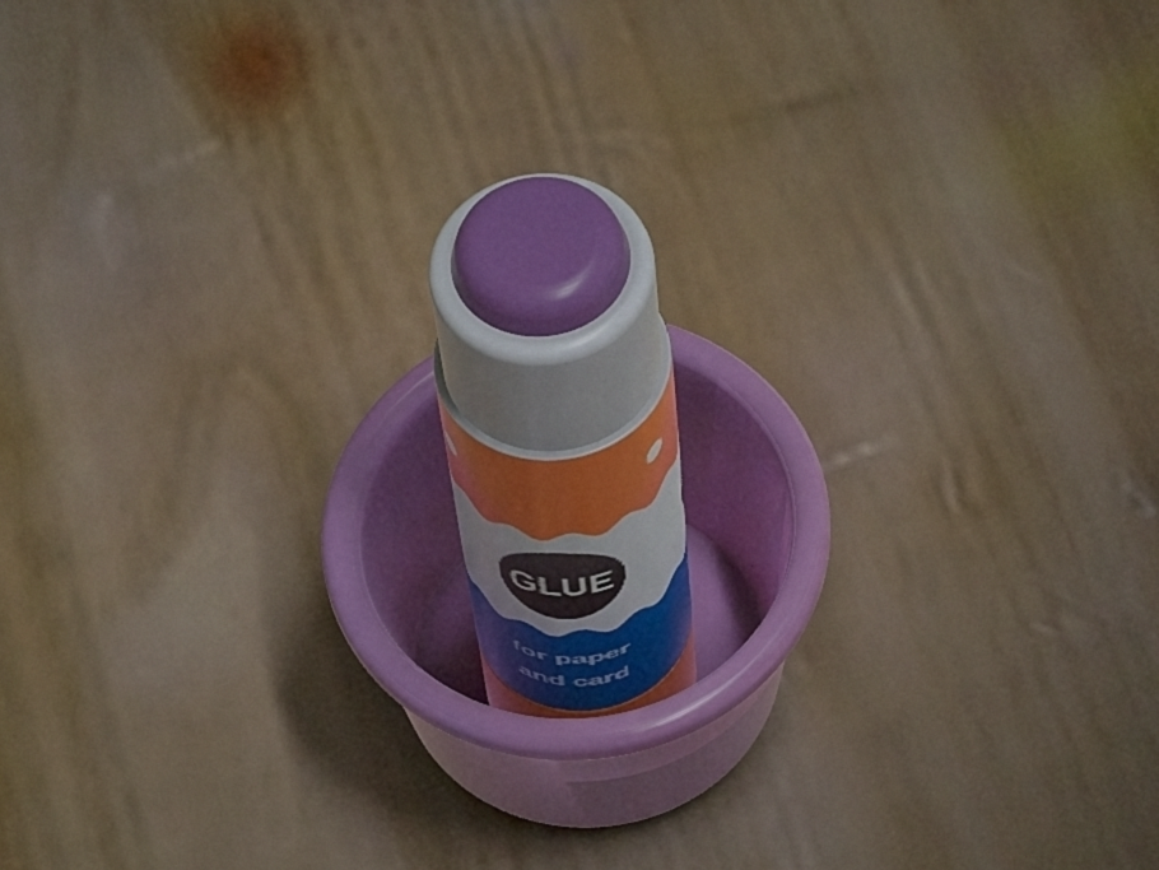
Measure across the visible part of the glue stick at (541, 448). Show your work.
Physical size: about 2.7 cm
Endpoints: (448, 460), (677, 431)
Apparent size = sqrt((677 - 448)^2 + (460 - 431)^2) = 231 px
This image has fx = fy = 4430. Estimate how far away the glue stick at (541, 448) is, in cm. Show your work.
Distance from the camera = focal length * physical size / apparent size = 4430 * 2.7 / 231 = 51.8 cm
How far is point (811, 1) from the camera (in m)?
0.63
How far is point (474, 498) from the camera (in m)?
0.52
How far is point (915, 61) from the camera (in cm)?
62.6
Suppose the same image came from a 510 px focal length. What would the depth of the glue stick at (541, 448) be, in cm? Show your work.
Distance from the camera = focal length * physical size / apparent size = 510 * 2.7 / 231 = 6.0 cm
